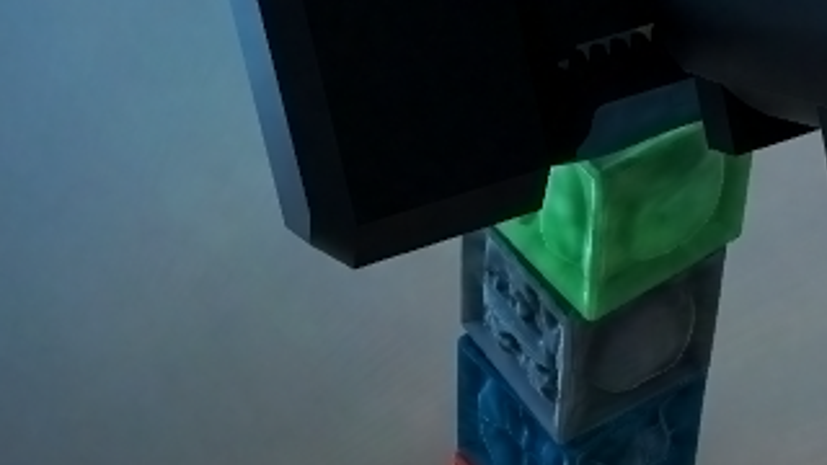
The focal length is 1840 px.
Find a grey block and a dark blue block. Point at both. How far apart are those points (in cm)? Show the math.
Grey block: pixel (575, 393), depth: about 51.6 cm
Dark blue block: pixel (497, 422), depth: about 55.4 cm
Difference across the image: about 2.8 cm
Depth difference = 55.4 - 51.6 = 3.8 cm
Distance = sqrt(difference across the image^2 + depth difference^2) = sqrt(2.8^2 + 3.8^2) = 4.7 cm
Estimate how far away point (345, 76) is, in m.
0.282
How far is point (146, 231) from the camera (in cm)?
72.9
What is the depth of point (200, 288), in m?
0.708
